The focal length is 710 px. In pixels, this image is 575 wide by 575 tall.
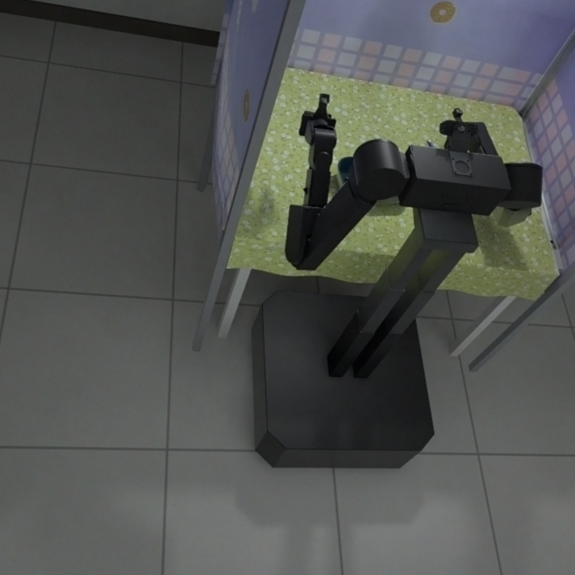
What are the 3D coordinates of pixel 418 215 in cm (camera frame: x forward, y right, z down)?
(182.5, 33.9, -18.6)

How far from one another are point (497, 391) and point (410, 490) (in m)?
0.615

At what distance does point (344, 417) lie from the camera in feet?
8.039

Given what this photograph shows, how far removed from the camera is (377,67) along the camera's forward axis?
8.412 feet

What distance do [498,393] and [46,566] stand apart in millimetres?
1815

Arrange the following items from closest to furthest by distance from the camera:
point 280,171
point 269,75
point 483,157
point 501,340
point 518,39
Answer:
1. point 269,75
2. point 483,157
3. point 280,171
4. point 518,39
5. point 501,340

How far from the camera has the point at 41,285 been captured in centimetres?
270.7

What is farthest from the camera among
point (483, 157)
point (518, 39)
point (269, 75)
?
point (518, 39)

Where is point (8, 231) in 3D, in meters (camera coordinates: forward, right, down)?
(2.790, -1.079, -0.216)

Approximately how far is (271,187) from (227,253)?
0.882 ft

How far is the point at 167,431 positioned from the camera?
253.3cm

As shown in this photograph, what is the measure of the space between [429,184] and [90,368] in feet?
4.787

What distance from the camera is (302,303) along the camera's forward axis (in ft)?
8.675

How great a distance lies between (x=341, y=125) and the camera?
8.084ft

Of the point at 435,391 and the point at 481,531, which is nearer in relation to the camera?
the point at 481,531

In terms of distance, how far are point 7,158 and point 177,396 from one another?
124.6 centimetres

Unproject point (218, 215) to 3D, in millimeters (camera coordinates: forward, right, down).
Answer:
(2280, -221, -230)

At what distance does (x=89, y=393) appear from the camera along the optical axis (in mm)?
2538

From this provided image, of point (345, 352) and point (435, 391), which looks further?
point (435, 391)

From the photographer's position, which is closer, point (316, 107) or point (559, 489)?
point (316, 107)

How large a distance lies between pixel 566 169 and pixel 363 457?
124.3cm

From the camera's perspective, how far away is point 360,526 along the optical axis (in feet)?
8.260

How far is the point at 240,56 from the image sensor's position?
195.4 centimetres
